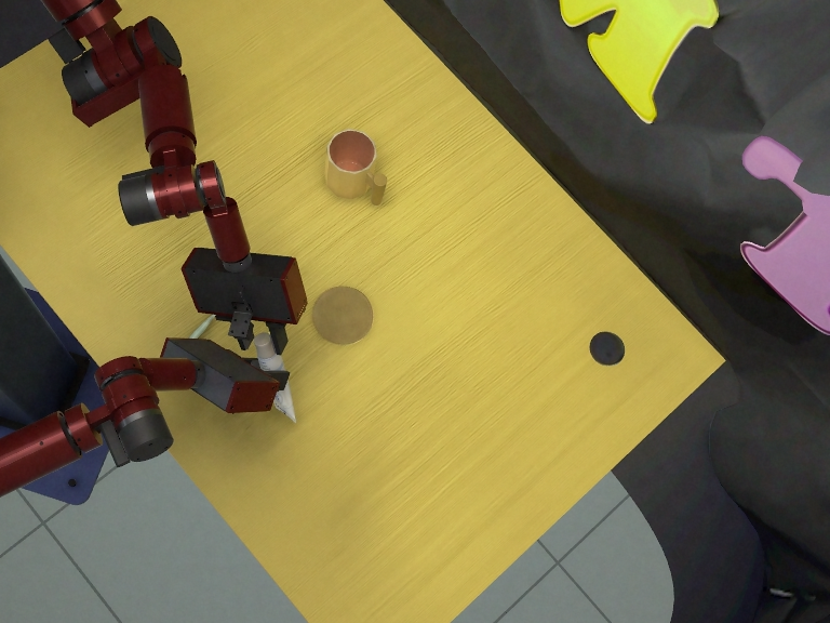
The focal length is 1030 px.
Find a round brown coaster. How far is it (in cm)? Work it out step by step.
Location: (342, 316)
Edge pixels: (312, 315), (373, 315)
Apparent span = 373 − 312 = 61 px
Real span ≈ 9.9 cm
Depth = focal length × real span ÷ apparent span = 1030 × 9.9 ÷ 61 = 167.2 cm
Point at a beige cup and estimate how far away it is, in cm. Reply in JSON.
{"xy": [345, 148], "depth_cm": 171.7}
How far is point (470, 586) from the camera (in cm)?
155.7
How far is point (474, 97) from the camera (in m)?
1.829
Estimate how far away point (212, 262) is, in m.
1.364
